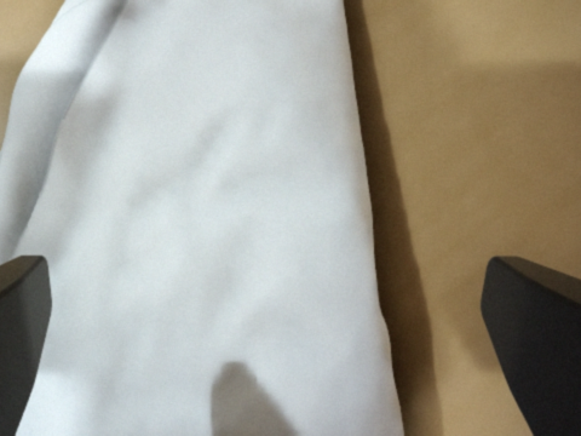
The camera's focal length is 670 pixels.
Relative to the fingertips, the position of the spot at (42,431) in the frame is lower.
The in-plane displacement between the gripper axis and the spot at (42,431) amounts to 46 millimetres left and 49 millimetres down.
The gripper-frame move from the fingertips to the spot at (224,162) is 6 millimetres left, 7 millimetres up and 46 millimetres forward.
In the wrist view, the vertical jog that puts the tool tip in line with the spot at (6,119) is 6 millimetres up.
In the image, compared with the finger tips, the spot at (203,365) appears lower.
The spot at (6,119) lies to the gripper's left.
